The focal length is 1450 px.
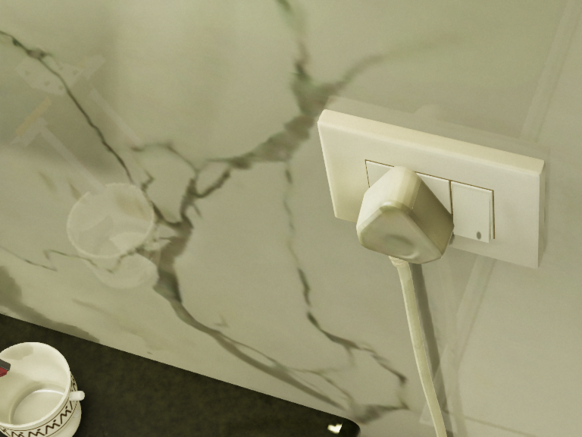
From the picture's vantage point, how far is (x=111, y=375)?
3.644 ft

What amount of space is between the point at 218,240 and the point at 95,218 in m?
0.09

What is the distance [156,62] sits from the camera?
76.2 cm

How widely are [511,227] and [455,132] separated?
6.7 centimetres

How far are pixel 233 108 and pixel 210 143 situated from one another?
4.5 centimetres

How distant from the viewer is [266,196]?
2.743ft

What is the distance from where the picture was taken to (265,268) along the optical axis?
0.91 metres

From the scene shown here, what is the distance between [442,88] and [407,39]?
34 millimetres

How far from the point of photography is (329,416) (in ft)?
3.50

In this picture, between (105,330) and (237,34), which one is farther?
(105,330)

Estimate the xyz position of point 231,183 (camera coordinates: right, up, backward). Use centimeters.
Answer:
(-3.4, 2.0, -83.9)

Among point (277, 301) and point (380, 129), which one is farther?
point (277, 301)

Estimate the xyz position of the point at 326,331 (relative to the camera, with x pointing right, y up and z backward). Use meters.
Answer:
(0.023, -0.074, -0.956)

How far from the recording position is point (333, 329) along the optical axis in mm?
949

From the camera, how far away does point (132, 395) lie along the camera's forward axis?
109.9cm

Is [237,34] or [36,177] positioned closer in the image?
[237,34]

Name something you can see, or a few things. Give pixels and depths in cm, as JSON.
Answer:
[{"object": "white wall socket", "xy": [488, 221], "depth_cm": 74.4}, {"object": "white plug", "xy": [396, 221], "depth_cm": 73.6}]

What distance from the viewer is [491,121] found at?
69.4 cm
